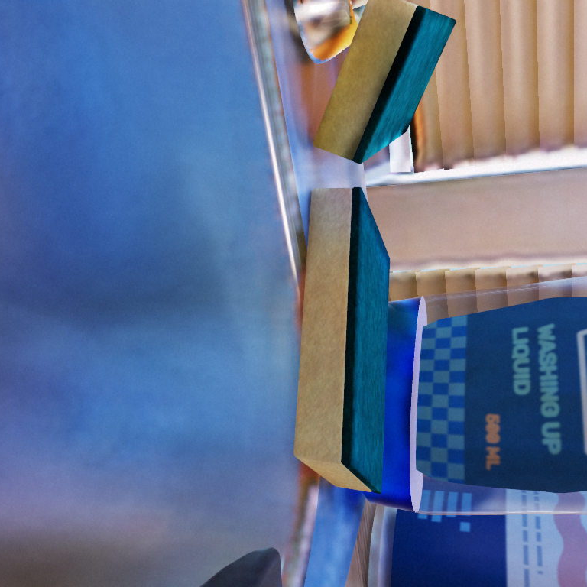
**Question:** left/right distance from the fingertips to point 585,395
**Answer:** Right by 73 mm

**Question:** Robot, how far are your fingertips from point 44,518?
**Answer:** 163 mm

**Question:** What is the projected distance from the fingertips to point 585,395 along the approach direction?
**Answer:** 103 mm

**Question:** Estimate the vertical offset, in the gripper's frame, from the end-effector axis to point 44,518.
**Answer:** Down by 18 mm

